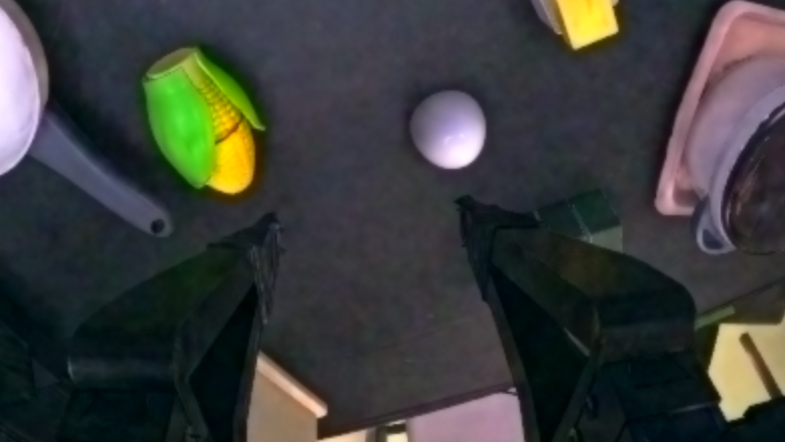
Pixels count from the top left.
> What lateral offset do the fingertips have to make up to be aligned with the white pot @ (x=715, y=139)? Give it in centimeters. Tell me briefly.
Something like 19.6 cm to the right.
> How far is the dark pot lid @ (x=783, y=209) from my fingertips? Give it in centimeters. Tell me briefly.
25.3 cm, roughly.
> To get my fingers lined up with the white egg @ (x=436, y=123), which way and how far do I move sideways? Give it in centimeters. Tell me briefly.
Roughly 3.8 cm to the right for the white egg @ (x=436, y=123).
